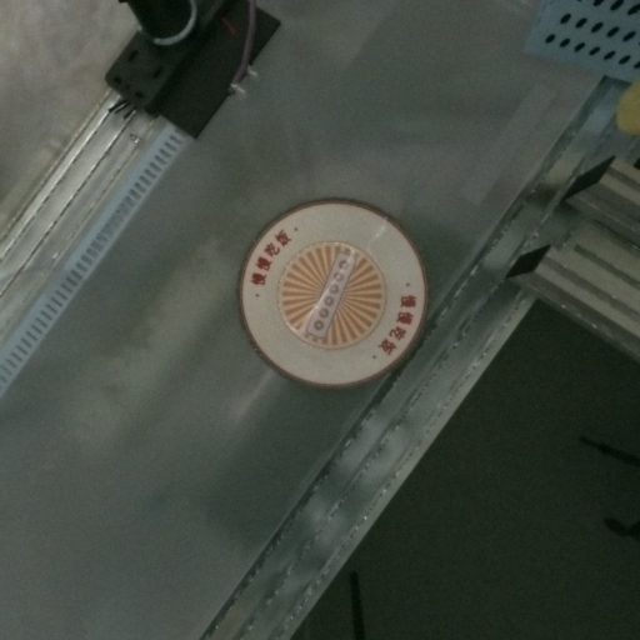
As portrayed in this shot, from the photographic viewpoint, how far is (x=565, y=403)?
0.934 m

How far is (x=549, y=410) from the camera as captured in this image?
936 millimetres

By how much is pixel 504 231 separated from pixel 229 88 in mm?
367

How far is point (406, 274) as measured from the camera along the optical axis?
0.690 feet

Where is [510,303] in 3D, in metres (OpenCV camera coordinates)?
(0.212, -0.019, 0.225)

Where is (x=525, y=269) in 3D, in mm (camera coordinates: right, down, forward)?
(203, -50, 199)

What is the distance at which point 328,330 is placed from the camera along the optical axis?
0.729ft

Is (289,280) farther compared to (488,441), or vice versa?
(488,441)

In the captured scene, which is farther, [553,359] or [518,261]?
[553,359]

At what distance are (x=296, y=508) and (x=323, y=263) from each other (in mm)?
284

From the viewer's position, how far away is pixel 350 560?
0.949m

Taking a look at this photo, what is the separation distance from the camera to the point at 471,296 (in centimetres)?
22.7

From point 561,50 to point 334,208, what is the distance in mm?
307

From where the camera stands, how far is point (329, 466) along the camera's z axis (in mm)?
235

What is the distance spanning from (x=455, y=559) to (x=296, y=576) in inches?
49.55

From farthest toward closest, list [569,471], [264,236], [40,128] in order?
[569,471], [40,128], [264,236]

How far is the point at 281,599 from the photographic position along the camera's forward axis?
0.730 ft
